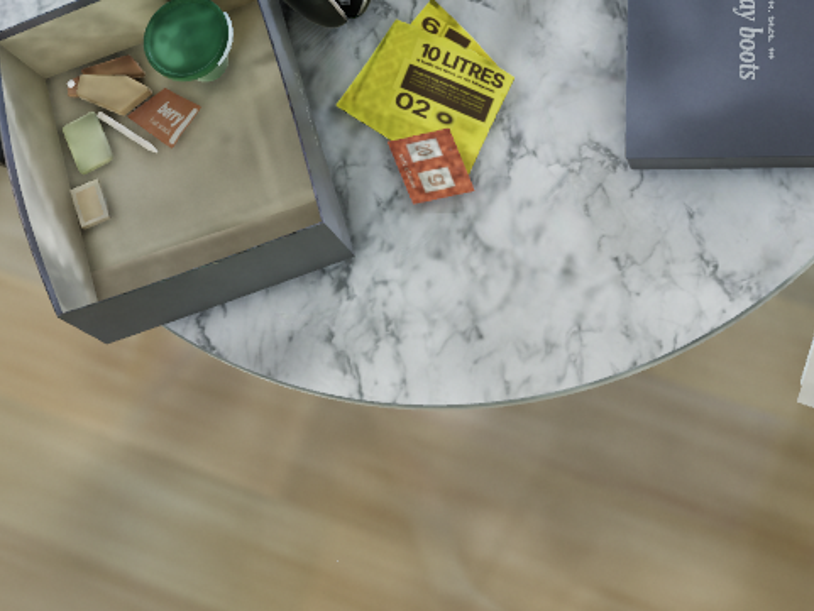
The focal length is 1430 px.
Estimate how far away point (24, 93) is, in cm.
145.7
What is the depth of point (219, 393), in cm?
218.0
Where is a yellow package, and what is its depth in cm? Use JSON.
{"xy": [422, 78], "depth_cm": 145.2}
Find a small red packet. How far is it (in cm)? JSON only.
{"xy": [432, 153], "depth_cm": 142.7}
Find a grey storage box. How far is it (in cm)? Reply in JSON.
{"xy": [190, 253], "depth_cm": 145.0}
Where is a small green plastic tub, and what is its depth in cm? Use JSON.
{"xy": [192, 29], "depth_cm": 143.1}
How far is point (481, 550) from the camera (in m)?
2.072
